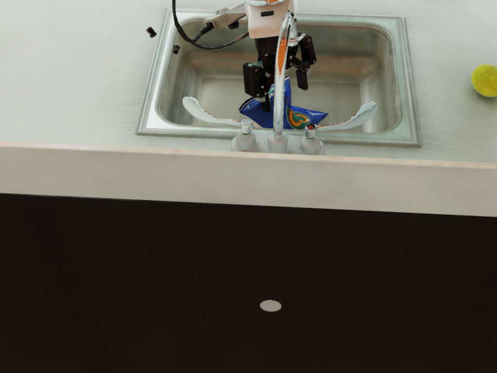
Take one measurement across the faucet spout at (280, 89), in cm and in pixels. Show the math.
Actual span ≈ 18.6 cm
Opposite edges: (273, 131), (293, 12)
Apparent span = √((293 − 273)² + (131 − 12)²) = 121 px
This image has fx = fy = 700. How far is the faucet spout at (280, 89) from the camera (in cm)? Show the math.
Distance = focal length × actual span / apparent span = 700 × 18.6 / 121 = 107.6 cm
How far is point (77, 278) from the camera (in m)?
1.268
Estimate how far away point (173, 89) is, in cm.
135.2
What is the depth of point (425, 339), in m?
1.353
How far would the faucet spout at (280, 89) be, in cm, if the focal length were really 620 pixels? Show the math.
Distance = focal length × actual span / apparent span = 620 × 18.6 / 121 = 95.3 cm
